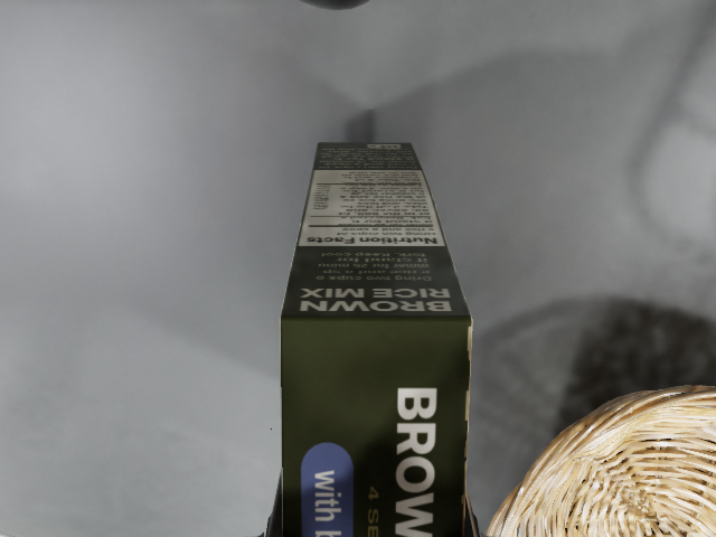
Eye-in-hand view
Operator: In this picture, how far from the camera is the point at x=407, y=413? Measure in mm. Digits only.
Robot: 166
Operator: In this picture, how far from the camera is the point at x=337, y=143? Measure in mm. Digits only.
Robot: 326
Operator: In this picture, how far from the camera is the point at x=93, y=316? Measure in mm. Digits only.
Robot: 375
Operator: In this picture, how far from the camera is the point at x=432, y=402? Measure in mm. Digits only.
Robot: 165
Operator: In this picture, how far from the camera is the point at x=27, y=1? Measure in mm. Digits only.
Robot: 343
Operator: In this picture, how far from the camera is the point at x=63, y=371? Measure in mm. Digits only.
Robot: 381
